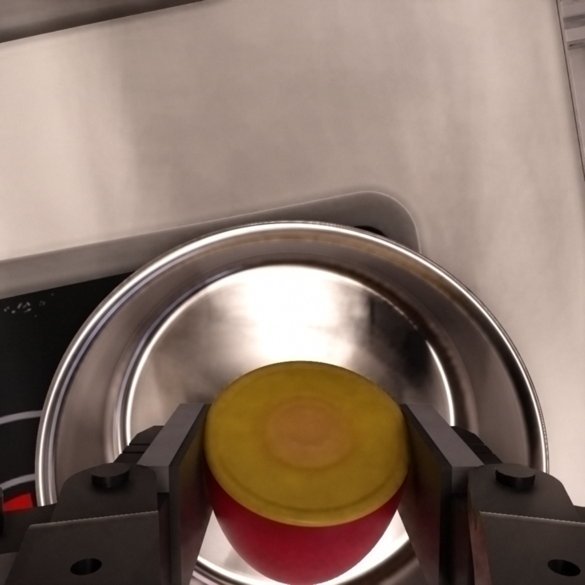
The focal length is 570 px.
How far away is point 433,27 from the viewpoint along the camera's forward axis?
0.450 ft

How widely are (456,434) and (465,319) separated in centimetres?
2.5

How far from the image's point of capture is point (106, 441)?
0.445 ft

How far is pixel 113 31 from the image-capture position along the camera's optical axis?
0.450 feet

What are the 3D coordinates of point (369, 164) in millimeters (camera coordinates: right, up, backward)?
(19, 31, -140)

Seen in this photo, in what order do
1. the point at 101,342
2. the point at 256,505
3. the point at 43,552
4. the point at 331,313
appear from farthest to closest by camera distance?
the point at 331,313 → the point at 101,342 → the point at 256,505 → the point at 43,552

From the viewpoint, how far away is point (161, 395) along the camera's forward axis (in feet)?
0.46

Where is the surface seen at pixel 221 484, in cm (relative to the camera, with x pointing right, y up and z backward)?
(-1.2, -3.2, -9.7)

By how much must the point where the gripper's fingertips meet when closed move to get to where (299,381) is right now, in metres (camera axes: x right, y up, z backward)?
(-0.001, 0.015, -0.001)

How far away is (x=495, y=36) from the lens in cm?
13.7

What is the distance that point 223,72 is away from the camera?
0.14m

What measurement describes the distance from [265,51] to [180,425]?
0.09 m

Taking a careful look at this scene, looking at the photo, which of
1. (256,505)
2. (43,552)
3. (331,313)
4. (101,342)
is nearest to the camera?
(43,552)

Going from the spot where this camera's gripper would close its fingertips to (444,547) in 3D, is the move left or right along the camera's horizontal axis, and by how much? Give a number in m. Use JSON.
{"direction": "right", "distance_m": 0.020}

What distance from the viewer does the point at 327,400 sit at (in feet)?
0.38

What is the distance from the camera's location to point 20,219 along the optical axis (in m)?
0.14

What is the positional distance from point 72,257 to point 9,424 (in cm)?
4.4

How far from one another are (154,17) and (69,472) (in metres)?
0.10

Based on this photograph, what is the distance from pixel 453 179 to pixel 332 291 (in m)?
0.04

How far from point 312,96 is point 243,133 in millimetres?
19

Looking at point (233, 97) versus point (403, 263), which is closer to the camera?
point (403, 263)

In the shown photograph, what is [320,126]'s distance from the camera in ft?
0.46

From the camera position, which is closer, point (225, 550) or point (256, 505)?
point (256, 505)

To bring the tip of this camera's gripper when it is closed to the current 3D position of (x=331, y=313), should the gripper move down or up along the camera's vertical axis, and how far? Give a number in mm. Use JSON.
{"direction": "up", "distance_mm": 29}

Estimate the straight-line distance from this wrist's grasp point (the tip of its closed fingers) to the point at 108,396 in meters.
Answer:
0.05

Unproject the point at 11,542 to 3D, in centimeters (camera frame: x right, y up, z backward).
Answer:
(-3.5, -3.1, -7.1)
